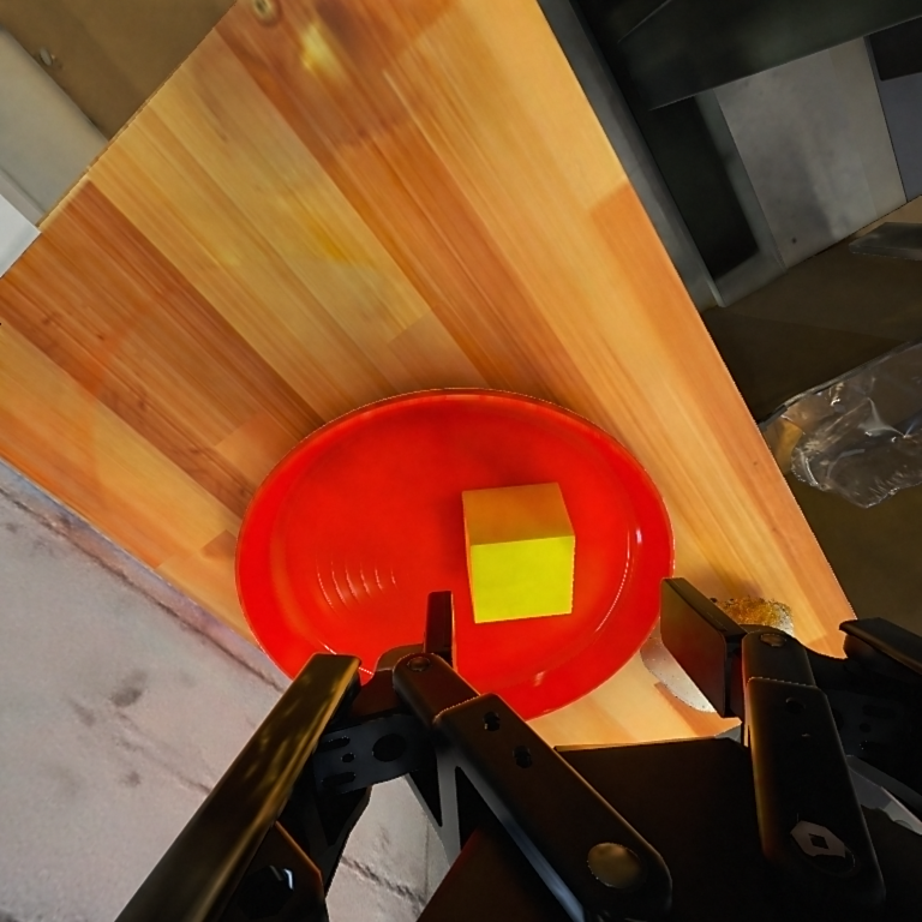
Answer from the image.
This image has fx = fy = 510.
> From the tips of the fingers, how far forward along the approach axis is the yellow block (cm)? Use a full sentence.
The axial distance from the jaws to the yellow block is 3.6cm.
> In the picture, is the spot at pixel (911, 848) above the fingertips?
No.
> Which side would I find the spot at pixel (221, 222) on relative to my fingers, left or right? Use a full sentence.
To reach the spot at pixel (221, 222), the hand has to go left.
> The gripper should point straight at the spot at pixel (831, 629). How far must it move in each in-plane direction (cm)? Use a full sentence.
Along its own axes, the gripper should go toward the spot at pixel (831, 629) by 16.5cm to the right and 5.8cm down.
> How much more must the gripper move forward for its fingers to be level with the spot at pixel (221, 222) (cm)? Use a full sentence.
For the fingertips to be even with the spot at pixel (221, 222), the arm must advance 2.5cm.
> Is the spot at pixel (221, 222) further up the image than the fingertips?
Yes.
